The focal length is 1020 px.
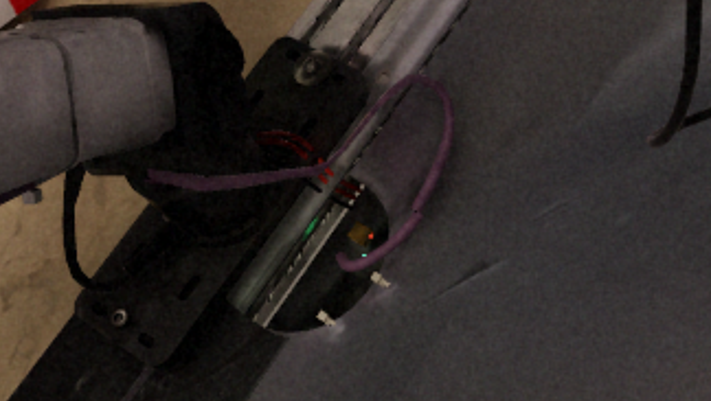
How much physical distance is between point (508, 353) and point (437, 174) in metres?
0.104

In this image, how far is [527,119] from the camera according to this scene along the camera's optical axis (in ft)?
1.875

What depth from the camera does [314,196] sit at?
1.941 ft

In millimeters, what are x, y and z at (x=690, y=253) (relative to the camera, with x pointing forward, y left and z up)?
(515, -173, -28)

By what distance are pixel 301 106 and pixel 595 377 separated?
0.746ft

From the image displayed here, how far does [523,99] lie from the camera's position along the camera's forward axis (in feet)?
1.893

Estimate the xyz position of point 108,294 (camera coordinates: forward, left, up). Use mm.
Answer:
(586, 134, -51)

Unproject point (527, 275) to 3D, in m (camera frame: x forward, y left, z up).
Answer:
(0.537, -0.091, -0.040)

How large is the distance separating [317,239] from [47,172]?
9.15 inches

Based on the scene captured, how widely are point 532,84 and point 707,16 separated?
0.108m

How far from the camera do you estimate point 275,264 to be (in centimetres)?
58.2

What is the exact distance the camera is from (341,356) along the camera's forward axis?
1.805 ft

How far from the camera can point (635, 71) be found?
0.563m

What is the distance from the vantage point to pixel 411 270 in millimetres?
557

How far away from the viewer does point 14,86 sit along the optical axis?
1.233ft

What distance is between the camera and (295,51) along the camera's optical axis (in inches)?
24.23
